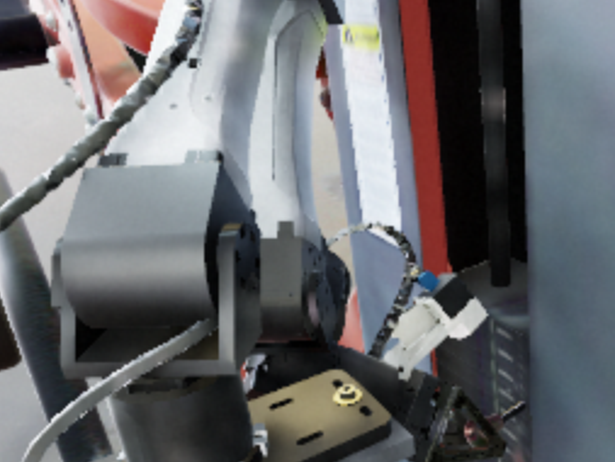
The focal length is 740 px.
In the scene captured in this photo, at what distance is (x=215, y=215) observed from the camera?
0.350m

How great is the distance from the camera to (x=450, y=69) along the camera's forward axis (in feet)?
2.556

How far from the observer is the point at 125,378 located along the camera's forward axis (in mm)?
347

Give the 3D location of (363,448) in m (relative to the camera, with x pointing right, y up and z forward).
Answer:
(0.030, -0.117, 0.392)

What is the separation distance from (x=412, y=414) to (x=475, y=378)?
17.5 centimetres

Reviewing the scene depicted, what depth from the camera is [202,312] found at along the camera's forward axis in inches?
13.63

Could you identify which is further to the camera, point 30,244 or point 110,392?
point 30,244

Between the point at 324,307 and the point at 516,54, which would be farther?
the point at 516,54

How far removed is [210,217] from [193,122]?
0.061 metres

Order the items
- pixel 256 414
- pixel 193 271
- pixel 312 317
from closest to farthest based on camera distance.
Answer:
1. pixel 193 271
2. pixel 256 414
3. pixel 312 317

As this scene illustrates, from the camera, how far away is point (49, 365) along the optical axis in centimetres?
60.1

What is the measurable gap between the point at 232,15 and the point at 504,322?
34.2 centimetres

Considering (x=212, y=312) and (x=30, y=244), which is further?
(x=30, y=244)

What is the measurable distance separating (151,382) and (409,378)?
25.1 cm

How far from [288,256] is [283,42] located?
0.150m

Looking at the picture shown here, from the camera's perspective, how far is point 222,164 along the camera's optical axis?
367 mm

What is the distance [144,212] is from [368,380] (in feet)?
0.824

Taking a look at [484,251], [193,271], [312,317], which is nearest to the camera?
[193,271]

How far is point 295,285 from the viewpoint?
0.475 metres

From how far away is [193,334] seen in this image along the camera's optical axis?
0.349m

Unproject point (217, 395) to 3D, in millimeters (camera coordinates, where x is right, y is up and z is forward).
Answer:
(-41, -77, 354)

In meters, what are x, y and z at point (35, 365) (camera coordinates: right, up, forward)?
(-0.201, -0.104, 0.603)

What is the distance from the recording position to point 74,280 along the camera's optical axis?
1.157 feet
